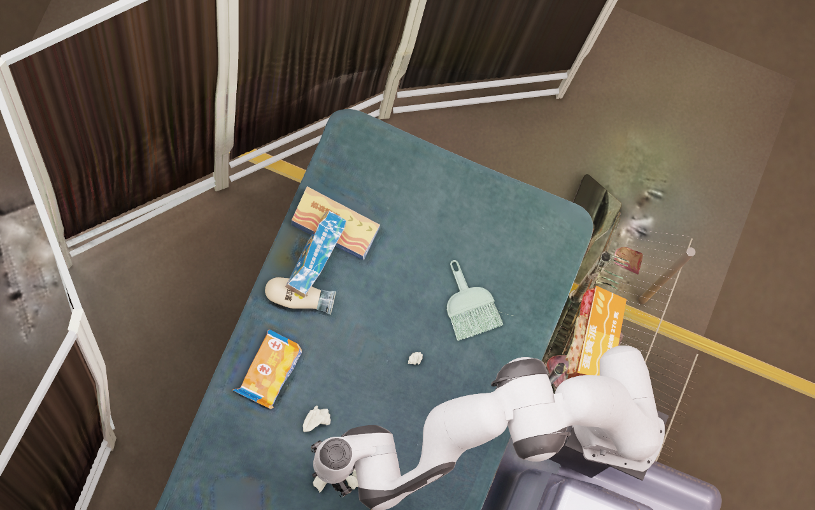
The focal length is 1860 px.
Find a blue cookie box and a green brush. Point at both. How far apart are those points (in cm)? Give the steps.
Blue cookie box: at (318, 247), depth ≈ 441.2 cm
Green brush: at (465, 301), depth ≈ 450.2 cm
Gap across the image ≈ 37.4 cm
Depth gap = 450.2 - 441.2 = 9.0 cm
Straight-line distance = √(gap across the image² + depth gap²) = √(37.4² + 9.0²) = 38.5 cm
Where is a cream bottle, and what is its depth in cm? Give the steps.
Position in the image: (278, 285)
Opposite edges: (266, 285), (317, 302)
Size in pixels = √((317 - 266)² + (302 - 285)²) = 54 px
Actual size ≈ 13.0 cm
Depth = focal length · actual size / size in pixels = 1860 · 13.0 / 54 = 447.8 cm
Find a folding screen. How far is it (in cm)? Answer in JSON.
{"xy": [121, 98], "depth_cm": 405.2}
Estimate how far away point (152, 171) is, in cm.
474.3
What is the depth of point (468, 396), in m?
3.900
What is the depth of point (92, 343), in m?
3.643
